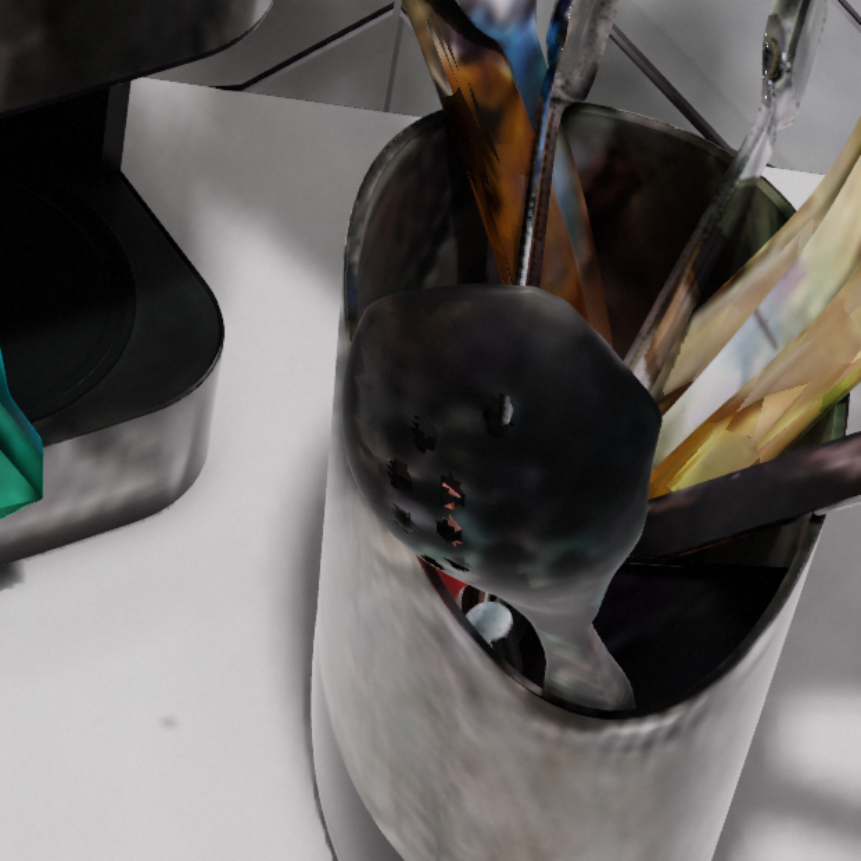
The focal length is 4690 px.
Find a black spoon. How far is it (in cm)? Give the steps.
Location: (587, 515)
Edge pixels: (353, 478), (647, 505)
Size in pixels = √((647 − 353)² + (505 − 478)²) = 295 px
Actual size ≈ 5.8 cm
Depth = focal length × actual size ÷ size in pixels = 4690 × 5.8 ÷ 295 = 92.2 cm
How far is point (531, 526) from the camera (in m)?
0.899
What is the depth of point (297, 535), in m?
1.277
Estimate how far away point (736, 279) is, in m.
1.146
